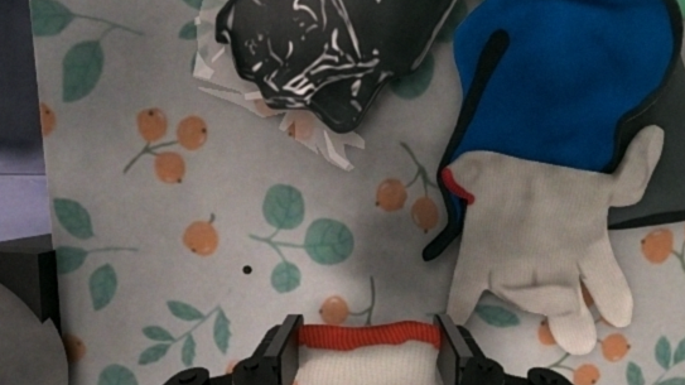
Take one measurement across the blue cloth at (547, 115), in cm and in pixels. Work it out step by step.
Physical span ≈ 13.0 cm
Opposite edges: (454, 33), (611, 172)
Span in the image = √((611 − 454)² + (172 − 33)²) = 210 px
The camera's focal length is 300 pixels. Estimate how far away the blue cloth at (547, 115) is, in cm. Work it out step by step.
Depth = focal length × physical span ÷ span in the image = 300 × 13.0 ÷ 210 = 18.6 cm
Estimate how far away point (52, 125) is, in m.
0.201
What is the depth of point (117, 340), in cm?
21.5
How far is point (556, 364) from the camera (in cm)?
21.0
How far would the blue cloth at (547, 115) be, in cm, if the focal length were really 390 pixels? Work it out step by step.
Depth = focal length × physical span ÷ span in the image = 390 × 13.0 ÷ 210 = 24.1 cm
